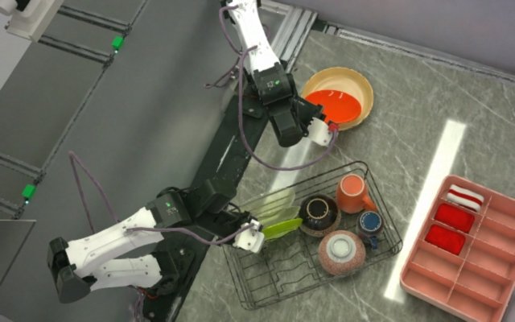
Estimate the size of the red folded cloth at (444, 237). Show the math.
True size ≈ 8.6 cm
Opposite edges: (428, 230), (462, 246)
Apparent size = √((462 - 428)² + (246 - 230)²) = 38 px
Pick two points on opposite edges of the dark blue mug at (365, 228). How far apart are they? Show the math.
True size ≈ 6.3 cm
Opposite edges: (356, 227), (382, 232)
Apparent size = √((382 - 356)² + (232 - 227)²) = 26 px
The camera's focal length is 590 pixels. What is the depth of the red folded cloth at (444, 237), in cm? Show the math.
Distance = focal length · true size / apparent size = 590 · 8.6 / 38 = 133.5 cm
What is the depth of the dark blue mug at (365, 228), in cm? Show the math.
Distance = focal length · true size / apparent size = 590 · 6.3 / 26 = 143.0 cm
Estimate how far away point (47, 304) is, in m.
1.54
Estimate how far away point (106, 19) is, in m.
1.86
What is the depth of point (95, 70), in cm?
276.2
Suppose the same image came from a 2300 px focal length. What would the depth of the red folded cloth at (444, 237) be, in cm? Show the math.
Distance = focal length · true size / apparent size = 2300 · 8.6 / 38 = 520.5 cm
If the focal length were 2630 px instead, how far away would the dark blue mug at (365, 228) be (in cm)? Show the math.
Distance = focal length · true size / apparent size = 2630 · 6.3 / 26 = 637.3 cm
